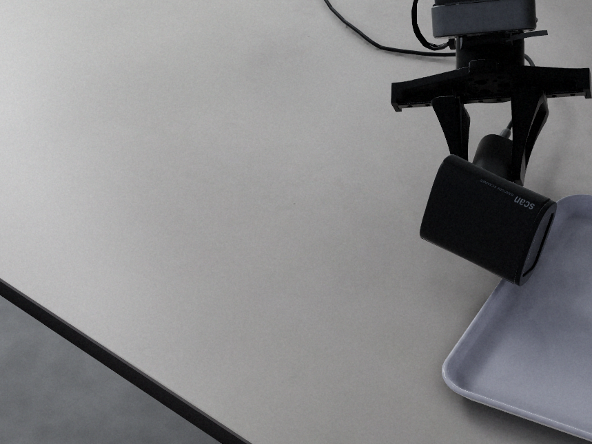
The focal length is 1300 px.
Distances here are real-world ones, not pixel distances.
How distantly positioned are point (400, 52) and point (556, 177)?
26.3 centimetres

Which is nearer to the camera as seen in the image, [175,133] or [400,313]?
[400,313]

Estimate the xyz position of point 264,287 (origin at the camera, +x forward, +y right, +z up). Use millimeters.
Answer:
(1069, -26, -54)

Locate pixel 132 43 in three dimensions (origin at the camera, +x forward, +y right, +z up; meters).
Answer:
(1.414, -0.178, 0.196)

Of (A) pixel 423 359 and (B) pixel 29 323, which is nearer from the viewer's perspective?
(A) pixel 423 359

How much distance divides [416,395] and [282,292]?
6.32 inches

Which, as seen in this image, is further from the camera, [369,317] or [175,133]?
[175,133]

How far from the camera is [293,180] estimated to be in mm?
1185

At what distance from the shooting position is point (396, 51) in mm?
1343

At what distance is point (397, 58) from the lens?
133.8cm

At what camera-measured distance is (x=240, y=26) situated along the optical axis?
1.422 m

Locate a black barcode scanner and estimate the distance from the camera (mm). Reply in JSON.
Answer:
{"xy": [507, 217], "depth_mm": 968}

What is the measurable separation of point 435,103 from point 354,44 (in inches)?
12.61

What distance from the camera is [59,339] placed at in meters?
2.169

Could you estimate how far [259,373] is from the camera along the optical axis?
0.989 m

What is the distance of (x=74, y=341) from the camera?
3.497 feet

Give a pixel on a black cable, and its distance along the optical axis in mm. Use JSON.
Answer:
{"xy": [389, 49], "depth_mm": 1346}

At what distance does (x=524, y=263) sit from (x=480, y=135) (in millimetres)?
269

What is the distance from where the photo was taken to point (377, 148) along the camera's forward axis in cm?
121.3
